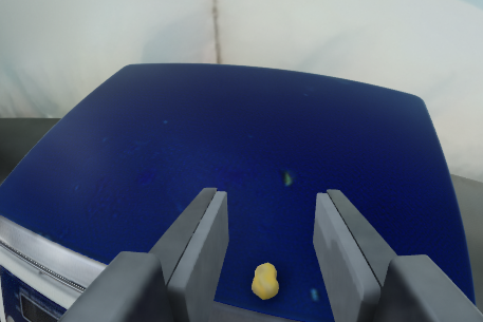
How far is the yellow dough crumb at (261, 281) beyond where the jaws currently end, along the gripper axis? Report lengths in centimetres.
0.9 centimetres in the pointing direction.
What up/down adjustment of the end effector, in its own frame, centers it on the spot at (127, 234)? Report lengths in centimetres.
Go 2.4 centimetres down.
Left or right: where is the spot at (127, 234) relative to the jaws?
I'd say left.
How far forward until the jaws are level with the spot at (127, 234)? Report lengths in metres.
The spot at (127, 234): 0.031 metres.
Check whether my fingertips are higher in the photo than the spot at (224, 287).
Yes.
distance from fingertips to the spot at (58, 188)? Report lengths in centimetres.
My estimate: 14.8 centimetres.
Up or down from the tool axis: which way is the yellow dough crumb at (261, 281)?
It's down in the gripper's frame.
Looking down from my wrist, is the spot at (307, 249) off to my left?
No
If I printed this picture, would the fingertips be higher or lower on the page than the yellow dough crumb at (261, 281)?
In the picture, the fingertips appear higher than the yellow dough crumb at (261, 281).
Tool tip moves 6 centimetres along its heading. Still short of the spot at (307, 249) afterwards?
No
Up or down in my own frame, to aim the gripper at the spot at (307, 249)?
Move the gripper down.
